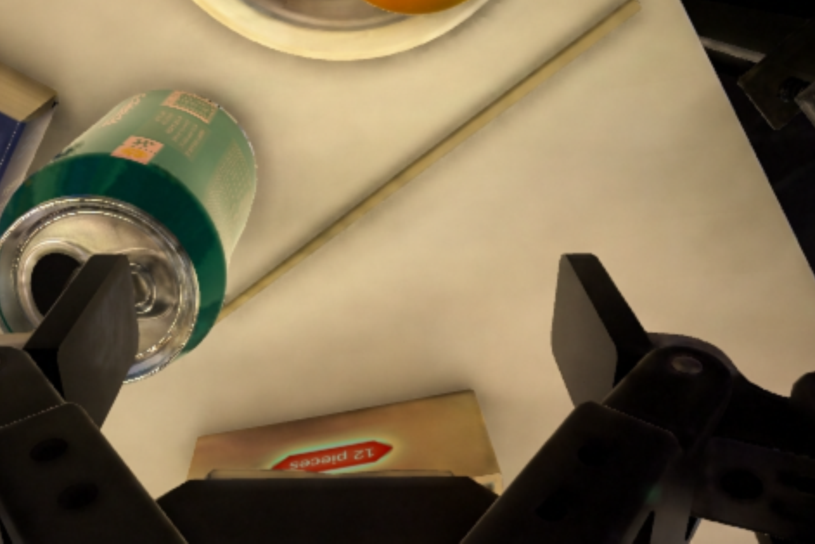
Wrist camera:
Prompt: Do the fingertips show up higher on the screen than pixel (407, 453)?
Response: Yes.

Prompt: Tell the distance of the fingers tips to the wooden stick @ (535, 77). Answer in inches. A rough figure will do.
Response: About 7 inches.

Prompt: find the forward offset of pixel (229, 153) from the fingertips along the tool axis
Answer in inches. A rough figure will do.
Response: About 4 inches.

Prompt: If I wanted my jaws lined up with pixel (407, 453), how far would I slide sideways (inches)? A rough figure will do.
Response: 1 inch to the right.

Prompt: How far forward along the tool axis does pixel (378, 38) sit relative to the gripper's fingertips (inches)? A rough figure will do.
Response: About 6 inches.

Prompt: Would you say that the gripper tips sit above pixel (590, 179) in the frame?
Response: No.

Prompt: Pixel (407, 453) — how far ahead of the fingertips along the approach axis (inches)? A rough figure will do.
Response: About 4 inches.

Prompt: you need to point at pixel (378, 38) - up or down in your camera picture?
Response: Up.

